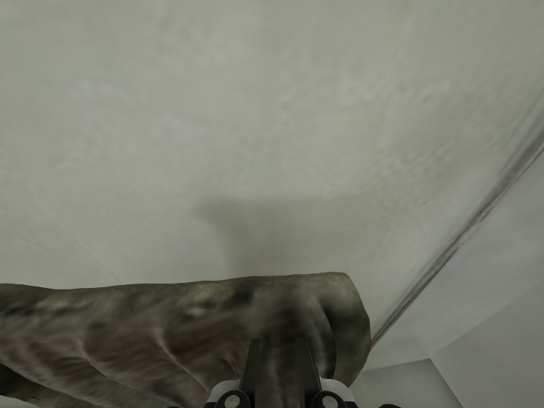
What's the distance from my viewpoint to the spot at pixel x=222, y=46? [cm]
I'd estimate 21.2cm.
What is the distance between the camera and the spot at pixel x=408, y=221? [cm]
42.9cm.
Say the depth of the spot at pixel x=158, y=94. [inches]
Approximately 9.0in.
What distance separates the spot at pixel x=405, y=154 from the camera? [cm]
I'd say 32.5cm.
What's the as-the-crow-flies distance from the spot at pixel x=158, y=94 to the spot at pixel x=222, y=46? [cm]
Best guess: 9.7cm.
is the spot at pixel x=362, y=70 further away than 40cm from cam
No
